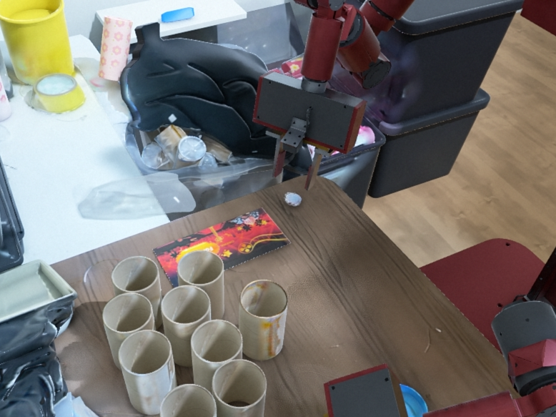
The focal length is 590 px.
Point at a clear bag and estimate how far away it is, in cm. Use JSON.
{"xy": [131, 192], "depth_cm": 105.4}
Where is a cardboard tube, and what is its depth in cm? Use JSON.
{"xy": [173, 413], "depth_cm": 68.4}
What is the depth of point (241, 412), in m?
0.644
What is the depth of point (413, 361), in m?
0.793
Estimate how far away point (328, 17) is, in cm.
80.5
